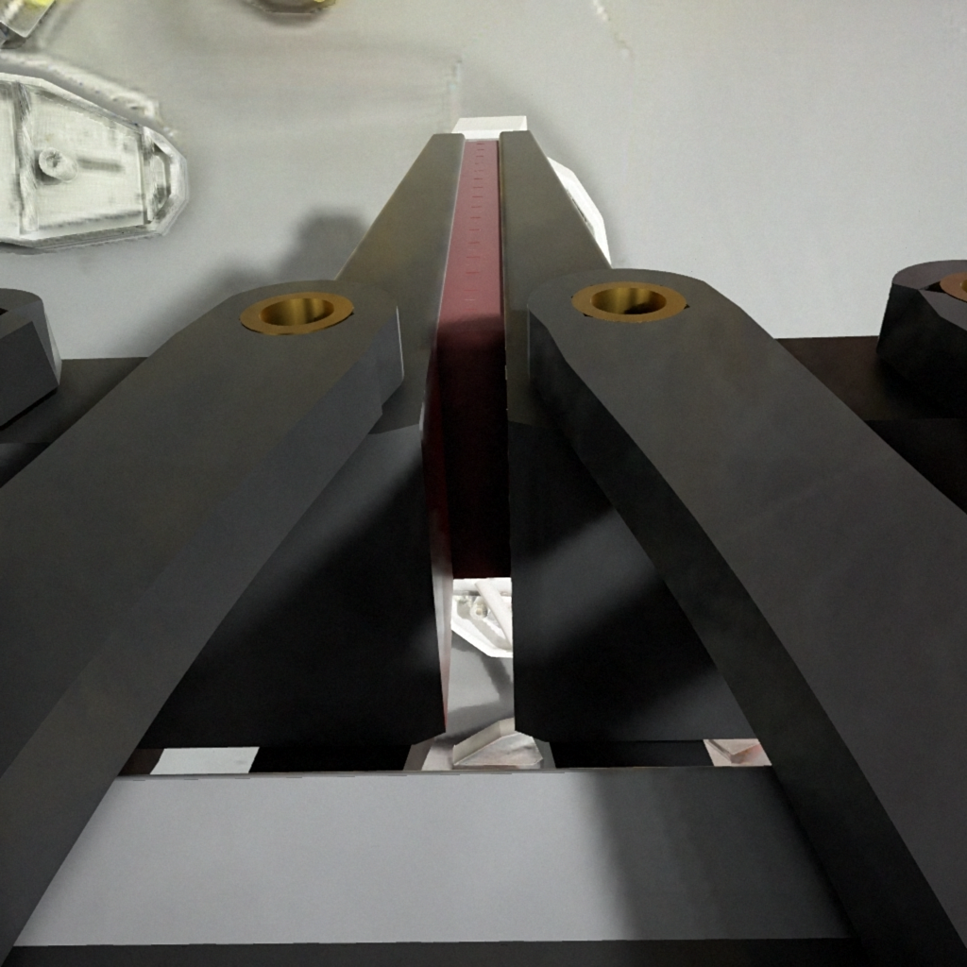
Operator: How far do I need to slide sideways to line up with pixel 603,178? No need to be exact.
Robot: Right: 3 centimetres.
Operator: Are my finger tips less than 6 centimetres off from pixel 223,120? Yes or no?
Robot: No.
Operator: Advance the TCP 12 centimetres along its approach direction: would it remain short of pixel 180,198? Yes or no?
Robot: No.
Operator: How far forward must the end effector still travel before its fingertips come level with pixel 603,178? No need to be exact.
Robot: 7 centimetres.
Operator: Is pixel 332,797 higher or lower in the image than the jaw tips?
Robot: Lower.
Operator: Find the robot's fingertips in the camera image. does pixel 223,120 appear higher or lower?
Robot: Higher.
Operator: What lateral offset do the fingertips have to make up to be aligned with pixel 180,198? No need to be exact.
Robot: Left: 7 centimetres.
